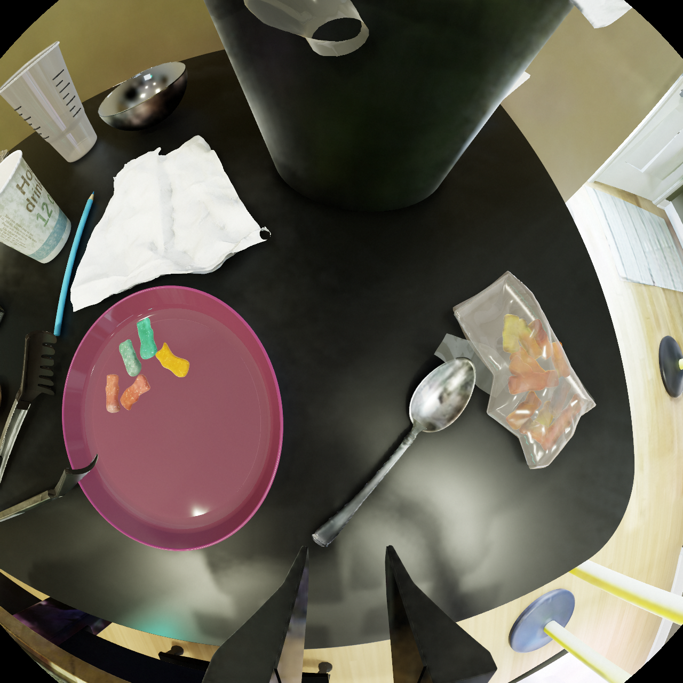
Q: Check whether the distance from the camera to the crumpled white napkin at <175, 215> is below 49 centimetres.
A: Yes
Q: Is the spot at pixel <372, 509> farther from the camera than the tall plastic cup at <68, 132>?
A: No
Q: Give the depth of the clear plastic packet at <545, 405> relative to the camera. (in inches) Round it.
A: Roughly 7 inches from the viewpoint.
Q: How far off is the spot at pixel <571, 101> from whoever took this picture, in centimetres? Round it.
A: Looks like 44 centimetres.
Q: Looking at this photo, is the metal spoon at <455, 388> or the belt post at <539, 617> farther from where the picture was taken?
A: It would be the belt post.
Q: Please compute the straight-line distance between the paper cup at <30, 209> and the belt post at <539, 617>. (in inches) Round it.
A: The distance is about 68 inches.
